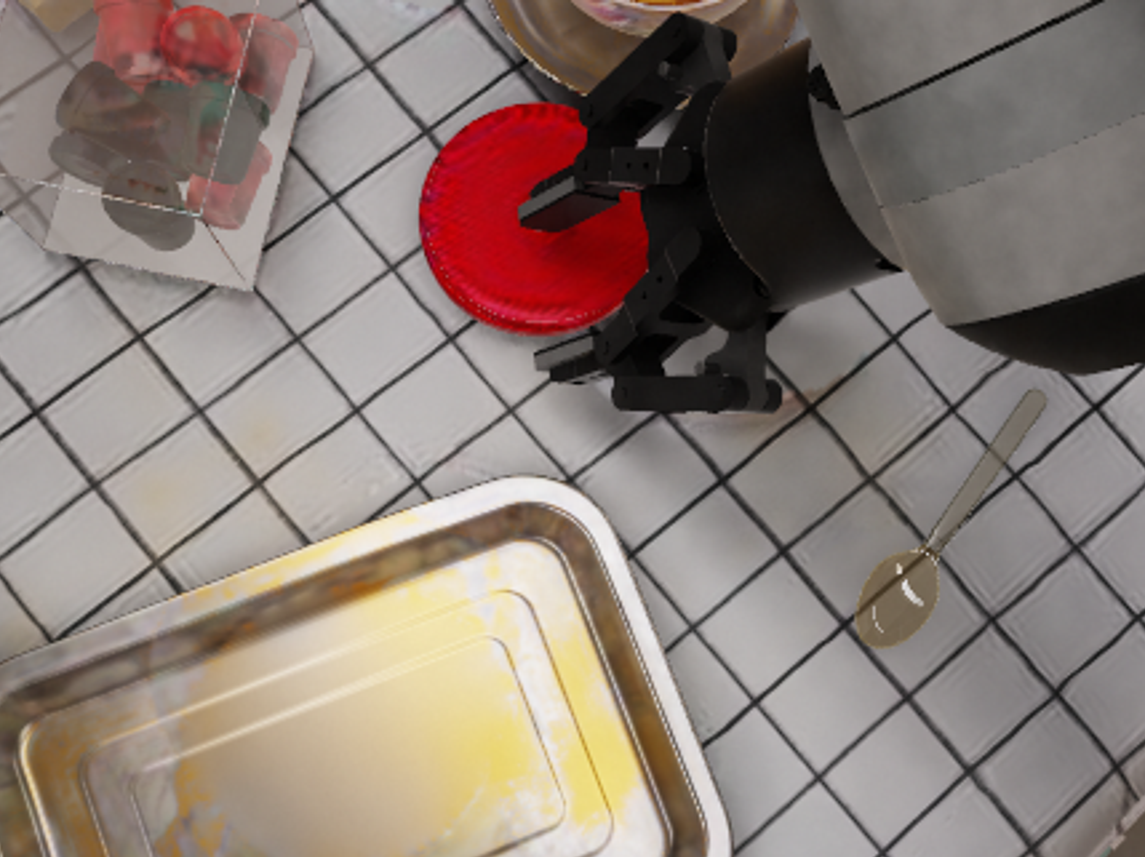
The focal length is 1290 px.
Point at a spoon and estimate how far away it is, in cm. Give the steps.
Location: (903, 602)
Opposite edges: (867, 643), (1036, 390)
Size in the image = √((1036 − 867)² + (643 − 390)²) = 304 px
True size ≈ 13.1 cm
Depth = focal length × true size / size in the image = 1290 × 13.1 / 304 = 55.6 cm
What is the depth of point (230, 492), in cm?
50.3
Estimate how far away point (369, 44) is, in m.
0.543
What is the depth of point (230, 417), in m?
0.509
